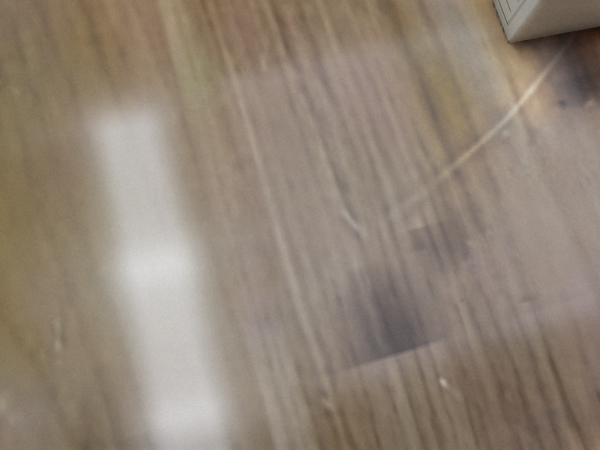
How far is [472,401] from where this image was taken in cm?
18.3

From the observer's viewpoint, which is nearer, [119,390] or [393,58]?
[119,390]

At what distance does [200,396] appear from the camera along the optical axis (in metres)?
0.178

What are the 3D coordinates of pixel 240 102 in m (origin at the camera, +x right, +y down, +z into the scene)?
(-0.018, -0.036, 0.199)

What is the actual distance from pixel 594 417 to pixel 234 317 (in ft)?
0.332

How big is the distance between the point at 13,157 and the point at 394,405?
12.5cm

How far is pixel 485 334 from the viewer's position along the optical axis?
0.188 m

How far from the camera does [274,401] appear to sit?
17.9cm

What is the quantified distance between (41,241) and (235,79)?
0.072 m

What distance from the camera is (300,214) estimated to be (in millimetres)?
192

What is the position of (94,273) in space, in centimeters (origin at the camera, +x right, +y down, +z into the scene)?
(-5.6, 1.3, 18.4)

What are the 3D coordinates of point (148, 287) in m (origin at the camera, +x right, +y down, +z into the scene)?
(-0.041, 0.017, 0.184)

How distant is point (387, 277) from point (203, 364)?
0.182 ft

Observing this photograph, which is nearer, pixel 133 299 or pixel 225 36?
pixel 133 299

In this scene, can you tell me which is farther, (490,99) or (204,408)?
(490,99)

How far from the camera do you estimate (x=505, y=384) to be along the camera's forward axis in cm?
18.5

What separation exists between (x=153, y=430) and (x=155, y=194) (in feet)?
0.209

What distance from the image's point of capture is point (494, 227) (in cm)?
19.6

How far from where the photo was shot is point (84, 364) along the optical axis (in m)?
0.178

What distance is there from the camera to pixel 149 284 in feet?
0.604
